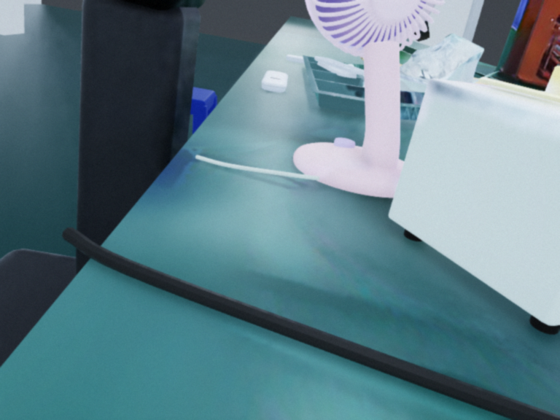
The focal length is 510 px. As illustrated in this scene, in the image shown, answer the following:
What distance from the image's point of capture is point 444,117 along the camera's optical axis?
11.35 inches

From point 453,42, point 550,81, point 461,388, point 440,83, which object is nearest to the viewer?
point 461,388

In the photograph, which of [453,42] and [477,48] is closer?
[477,48]

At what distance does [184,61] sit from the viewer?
0.758 m

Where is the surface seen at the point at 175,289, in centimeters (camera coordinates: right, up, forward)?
(-4.5, -3.4, 22.1)

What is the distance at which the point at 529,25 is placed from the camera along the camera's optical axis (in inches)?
64.26

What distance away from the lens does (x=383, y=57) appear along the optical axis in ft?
1.293

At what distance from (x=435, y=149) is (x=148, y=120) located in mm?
527

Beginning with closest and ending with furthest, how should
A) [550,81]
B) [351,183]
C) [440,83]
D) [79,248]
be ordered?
1. [79,248]
2. [440,83]
3. [550,81]
4. [351,183]

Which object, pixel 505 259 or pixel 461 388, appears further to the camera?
pixel 505 259

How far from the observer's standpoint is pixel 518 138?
0.246 meters

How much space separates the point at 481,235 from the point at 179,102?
59.4 centimetres

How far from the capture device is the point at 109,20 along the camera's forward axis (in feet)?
2.244

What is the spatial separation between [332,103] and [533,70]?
110.9 centimetres

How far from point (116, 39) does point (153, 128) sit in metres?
0.128

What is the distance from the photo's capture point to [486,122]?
0.263 metres

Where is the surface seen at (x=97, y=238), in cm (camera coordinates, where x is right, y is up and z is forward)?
(-28.6, -4.4, 80.4)

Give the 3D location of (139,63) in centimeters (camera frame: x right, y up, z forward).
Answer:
(-19.3, 20.1, 70.3)

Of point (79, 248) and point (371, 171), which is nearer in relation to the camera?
point (79, 248)

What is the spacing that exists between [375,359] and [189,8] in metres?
0.690

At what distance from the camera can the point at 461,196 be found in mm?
278

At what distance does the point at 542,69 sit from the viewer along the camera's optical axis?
1529mm

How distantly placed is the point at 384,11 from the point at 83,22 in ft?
1.552
